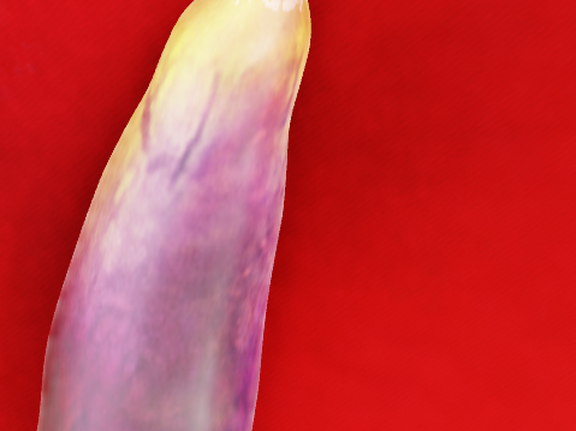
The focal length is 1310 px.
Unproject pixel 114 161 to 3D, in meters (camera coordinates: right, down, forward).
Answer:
(-0.029, -0.009, 0.226)

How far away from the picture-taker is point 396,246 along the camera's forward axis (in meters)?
0.258

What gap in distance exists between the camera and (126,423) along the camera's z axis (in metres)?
0.236

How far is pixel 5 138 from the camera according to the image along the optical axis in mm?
254

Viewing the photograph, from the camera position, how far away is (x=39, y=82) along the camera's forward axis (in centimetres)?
24.8

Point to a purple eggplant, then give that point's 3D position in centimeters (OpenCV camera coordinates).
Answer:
(184, 190), at (-1.7, -0.4, 21.7)

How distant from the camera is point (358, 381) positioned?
27.4cm

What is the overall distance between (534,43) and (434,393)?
8.0 centimetres

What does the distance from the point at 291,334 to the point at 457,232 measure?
42 mm

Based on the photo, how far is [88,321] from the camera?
9.20 inches

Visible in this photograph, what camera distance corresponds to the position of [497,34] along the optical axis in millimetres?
235

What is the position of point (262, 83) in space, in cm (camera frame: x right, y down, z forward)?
(-0.4, -2.1, 20.9)

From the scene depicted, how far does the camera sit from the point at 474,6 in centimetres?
23.3

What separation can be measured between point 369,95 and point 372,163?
14mm
